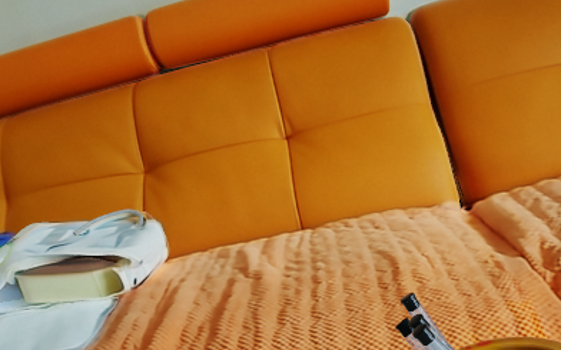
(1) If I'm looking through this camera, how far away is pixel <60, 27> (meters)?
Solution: 1.68
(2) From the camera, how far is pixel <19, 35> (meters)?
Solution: 1.70
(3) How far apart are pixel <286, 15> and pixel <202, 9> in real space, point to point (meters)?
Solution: 0.21
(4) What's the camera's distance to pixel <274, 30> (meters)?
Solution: 1.48
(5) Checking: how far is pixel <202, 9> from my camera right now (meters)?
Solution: 1.48
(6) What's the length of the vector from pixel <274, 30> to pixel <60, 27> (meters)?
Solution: 0.64
